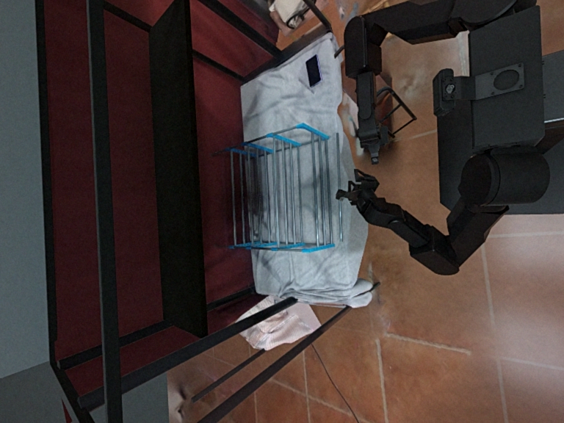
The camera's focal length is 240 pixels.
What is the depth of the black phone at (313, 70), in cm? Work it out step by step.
Physical span ≈ 16.2 cm
Endpoints: (311, 57), (316, 85)
Span in the image = √((316 − 311)² + (85 − 57)²) = 28 px
Distance = focal length × physical span / span in the image = 240 × 16.2 / 28 = 138.9 cm
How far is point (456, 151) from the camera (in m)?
1.11
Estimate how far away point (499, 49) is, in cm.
51.2
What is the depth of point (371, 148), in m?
0.94
